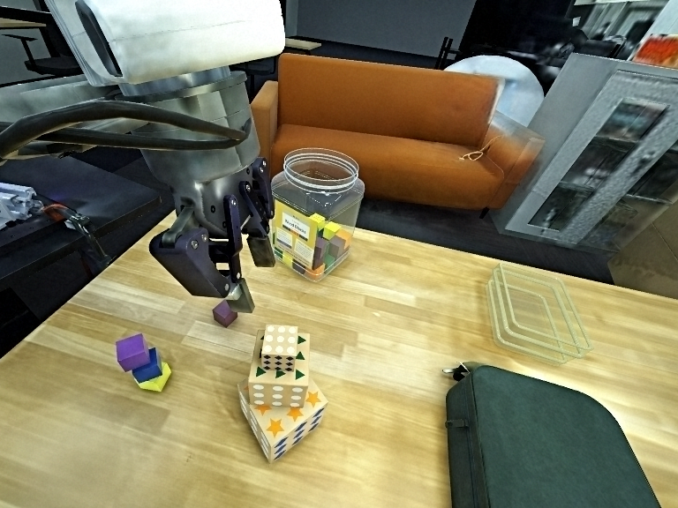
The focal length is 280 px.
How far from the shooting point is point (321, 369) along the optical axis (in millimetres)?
385

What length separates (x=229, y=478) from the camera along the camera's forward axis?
27.6 centimetres

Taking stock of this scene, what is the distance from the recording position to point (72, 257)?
1.308 metres

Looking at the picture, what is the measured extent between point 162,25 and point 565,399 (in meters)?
0.468

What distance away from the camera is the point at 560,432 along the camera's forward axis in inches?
12.36

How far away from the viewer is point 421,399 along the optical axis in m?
0.384

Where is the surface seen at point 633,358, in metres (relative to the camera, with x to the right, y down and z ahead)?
(0.474, 0.173, 0.512)

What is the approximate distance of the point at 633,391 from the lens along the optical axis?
0.463m

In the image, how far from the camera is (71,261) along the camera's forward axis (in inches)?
50.79

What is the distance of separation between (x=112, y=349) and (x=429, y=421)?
1.398 ft

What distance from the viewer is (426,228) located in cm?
210.7

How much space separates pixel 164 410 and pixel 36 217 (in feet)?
1.332

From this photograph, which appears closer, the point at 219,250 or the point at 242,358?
the point at 219,250

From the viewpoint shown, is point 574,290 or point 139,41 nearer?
point 139,41

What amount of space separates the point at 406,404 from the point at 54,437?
1.330ft

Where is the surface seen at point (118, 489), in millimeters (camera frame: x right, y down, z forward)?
(-218, 233, 249)

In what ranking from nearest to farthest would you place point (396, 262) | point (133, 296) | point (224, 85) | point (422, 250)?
1. point (224, 85)
2. point (133, 296)
3. point (396, 262)
4. point (422, 250)
